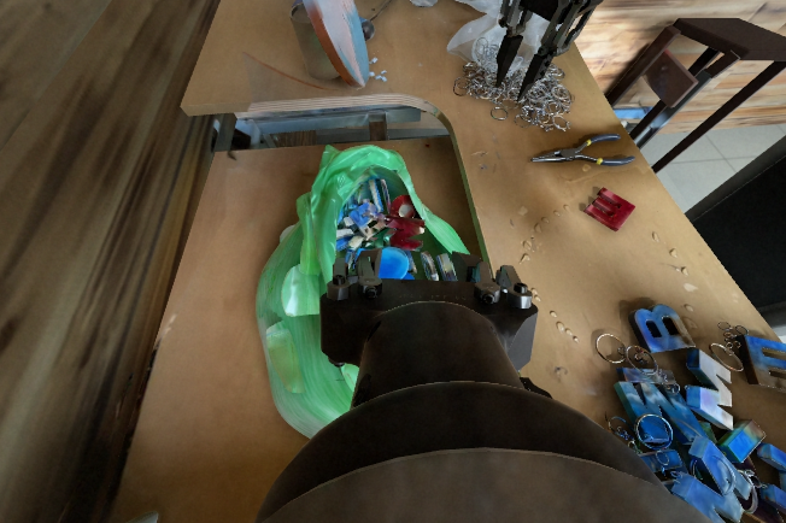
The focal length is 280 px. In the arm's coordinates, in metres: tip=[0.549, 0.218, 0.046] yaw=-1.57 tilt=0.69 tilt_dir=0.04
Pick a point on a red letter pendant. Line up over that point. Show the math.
Red letter pendant: at (396, 221)
Where the gripper would land: (413, 285)
Gap right in the picture ≈ -0.023 m
Gap up in the picture ≈ 0.068 m
Picture right, in the arm's axes = (cos(yaw), sin(yaw)) = (cos(-1.57), sin(-1.57)) = (0.001, -1.000)
Picture up, in the arm's axes = (-sin(yaw), cos(yaw)) = (1.000, 0.001)
Move = gap right × picture right + gap up × picture up = -0.023 × (0.001, -1.000) + 0.068 × (1.000, 0.001) = (0.068, 0.023) m
Target = tip + move = (0.549, 0.218) + (0.068, 0.023) = (0.617, 0.241) m
Length of the move = √(0.068² + 0.023²) = 0.072 m
Lined up to begin with (within 0.02 m)? 0.072 ≥ 0.02, so no
